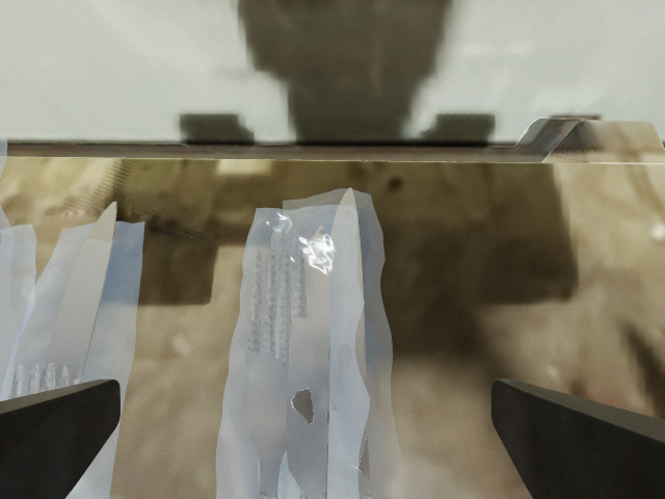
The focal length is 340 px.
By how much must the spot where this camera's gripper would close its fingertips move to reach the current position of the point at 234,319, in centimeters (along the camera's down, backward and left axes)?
(-0.9, -5.1, 3.2)

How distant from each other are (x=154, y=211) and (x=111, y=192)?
0.076ft

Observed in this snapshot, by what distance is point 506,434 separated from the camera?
7.2 centimetres

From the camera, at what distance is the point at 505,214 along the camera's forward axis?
14.8cm

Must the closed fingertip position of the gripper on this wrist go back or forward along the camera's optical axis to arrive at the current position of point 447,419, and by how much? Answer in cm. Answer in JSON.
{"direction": "forward", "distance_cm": 3.7}

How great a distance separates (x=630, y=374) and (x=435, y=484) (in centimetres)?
8.2

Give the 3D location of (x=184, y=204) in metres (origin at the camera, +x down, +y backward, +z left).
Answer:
(-0.020, -0.150, 0.066)

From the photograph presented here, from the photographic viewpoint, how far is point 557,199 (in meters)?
0.151

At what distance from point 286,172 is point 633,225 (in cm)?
15.4

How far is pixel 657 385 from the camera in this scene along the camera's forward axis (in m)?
0.121

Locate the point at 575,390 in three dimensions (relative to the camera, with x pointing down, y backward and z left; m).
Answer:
(0.050, -0.120, -0.086)

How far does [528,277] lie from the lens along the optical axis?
0.137 meters

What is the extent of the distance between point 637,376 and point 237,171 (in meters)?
0.179

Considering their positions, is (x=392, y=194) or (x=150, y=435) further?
(x=392, y=194)

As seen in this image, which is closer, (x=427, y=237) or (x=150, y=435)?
(x=150, y=435)

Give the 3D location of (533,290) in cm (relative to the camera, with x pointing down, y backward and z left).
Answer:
(1.6, -13.5, -8.0)

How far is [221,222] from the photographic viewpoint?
0.479 ft

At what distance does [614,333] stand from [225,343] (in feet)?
0.482

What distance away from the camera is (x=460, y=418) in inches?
4.59

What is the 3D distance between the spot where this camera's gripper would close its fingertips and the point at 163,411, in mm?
68

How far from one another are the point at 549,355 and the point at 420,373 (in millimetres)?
49

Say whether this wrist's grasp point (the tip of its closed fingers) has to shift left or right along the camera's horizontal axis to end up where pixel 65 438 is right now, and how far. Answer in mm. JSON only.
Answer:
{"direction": "left", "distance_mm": 43}

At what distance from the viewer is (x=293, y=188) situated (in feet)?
0.502

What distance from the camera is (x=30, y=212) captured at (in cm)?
14.8

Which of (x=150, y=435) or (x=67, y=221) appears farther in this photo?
(x=67, y=221)
